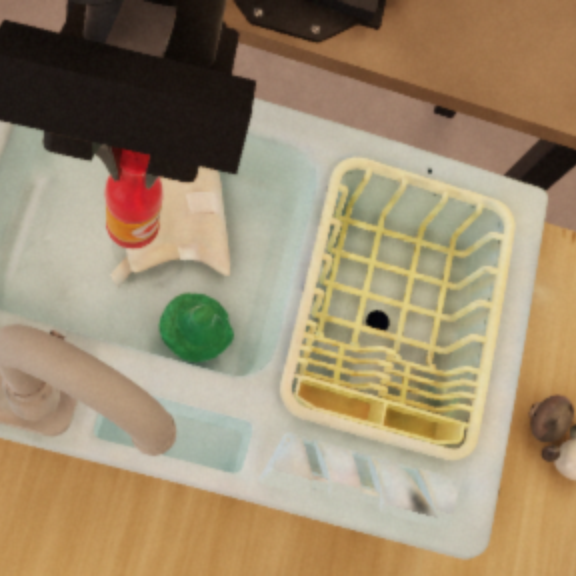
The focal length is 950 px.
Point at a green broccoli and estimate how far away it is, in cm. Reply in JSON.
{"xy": [195, 315], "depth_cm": 61.1}
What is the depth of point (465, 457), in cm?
60.3
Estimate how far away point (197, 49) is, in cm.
39.0
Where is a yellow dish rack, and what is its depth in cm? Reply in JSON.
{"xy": [395, 425], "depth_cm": 64.0}
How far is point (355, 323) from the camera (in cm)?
66.7
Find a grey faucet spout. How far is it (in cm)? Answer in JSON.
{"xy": [27, 359], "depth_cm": 40.1}
